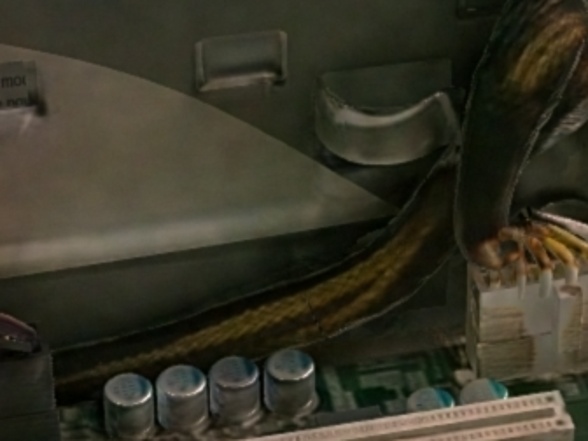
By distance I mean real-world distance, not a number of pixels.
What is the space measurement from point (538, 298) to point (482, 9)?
1.98 inches

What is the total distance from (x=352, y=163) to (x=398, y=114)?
22mm

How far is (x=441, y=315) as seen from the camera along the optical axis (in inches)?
21.33

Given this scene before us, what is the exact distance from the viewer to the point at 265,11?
1.619 ft

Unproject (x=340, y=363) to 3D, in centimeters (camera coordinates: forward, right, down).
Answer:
(53.2, 0.8, 2.4)

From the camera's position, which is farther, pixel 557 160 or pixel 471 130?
pixel 557 160

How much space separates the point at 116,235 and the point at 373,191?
0.143 ft

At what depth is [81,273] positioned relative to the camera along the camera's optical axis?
51.8 centimetres

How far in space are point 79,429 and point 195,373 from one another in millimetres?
21

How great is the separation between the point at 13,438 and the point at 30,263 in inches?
1.13

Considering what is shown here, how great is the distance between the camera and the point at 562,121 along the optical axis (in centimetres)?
50.4

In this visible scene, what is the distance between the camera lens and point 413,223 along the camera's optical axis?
0.52m

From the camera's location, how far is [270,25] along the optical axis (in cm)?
49.6

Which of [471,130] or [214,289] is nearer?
[471,130]

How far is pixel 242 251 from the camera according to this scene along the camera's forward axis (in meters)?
0.52

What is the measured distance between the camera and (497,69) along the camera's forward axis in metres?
0.49

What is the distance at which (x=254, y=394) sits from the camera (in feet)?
1.70

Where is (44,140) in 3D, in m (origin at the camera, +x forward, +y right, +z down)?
(0.500, -0.040, -0.013)

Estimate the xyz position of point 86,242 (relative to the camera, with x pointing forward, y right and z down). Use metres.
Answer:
(0.515, -0.034, 0.004)

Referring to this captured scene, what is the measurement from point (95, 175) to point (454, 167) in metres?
0.06
